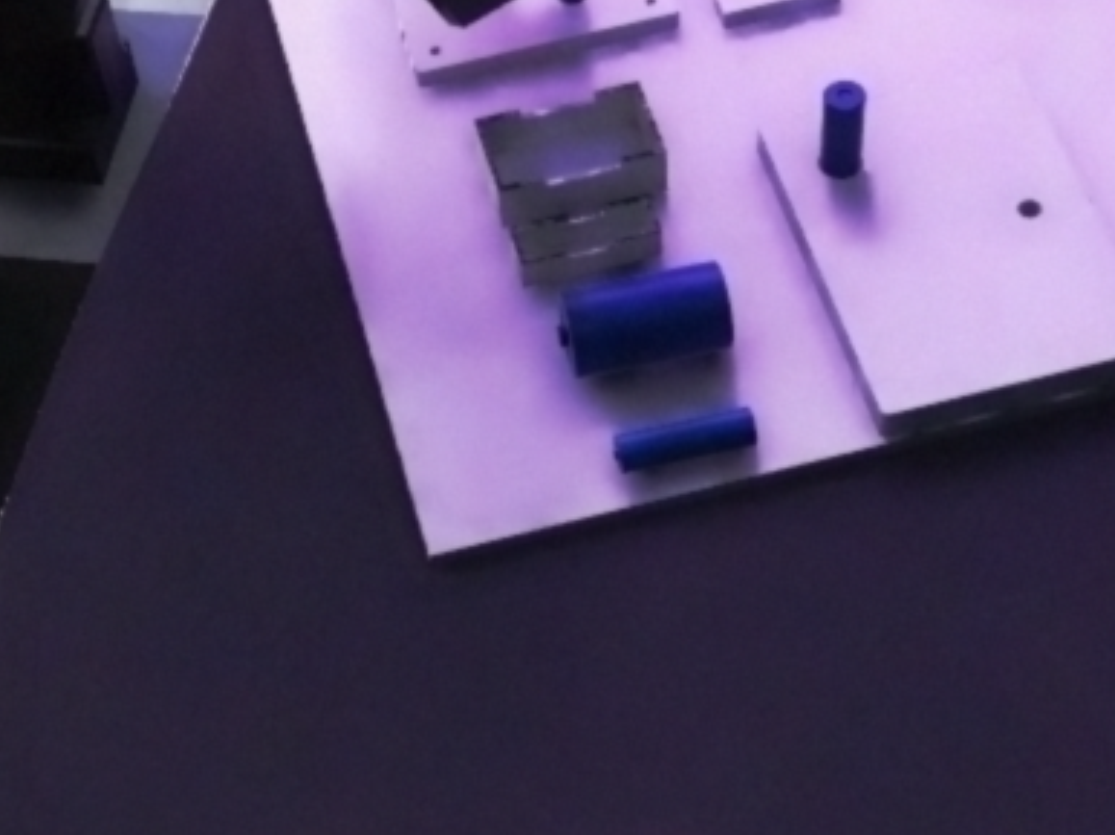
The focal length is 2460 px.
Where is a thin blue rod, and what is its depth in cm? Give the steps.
Position in the image: (686, 437)
Opposite edges: (612, 456), (756, 424)
Size in pixels = sqrt((756 - 612)^2 + (456 - 424)^2) = 148 px
Physical size ≈ 5.2 cm
Distance = focal length * physical size / size in pixels = 2460 * 5.2 / 148 = 86.4 cm
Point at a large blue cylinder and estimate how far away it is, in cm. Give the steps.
Position in the image: (616, 307)
Opposite edges: (557, 337), (730, 302)
Size in pixels = sqrt((730 - 557)^2 + (337 - 302)^2) = 177 px
Physical size ≈ 6.3 cm
Distance = focal length * physical size / size in pixels = 2460 * 6.3 / 177 = 87.6 cm
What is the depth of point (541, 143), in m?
0.96
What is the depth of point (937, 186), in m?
0.93
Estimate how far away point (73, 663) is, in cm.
86.2
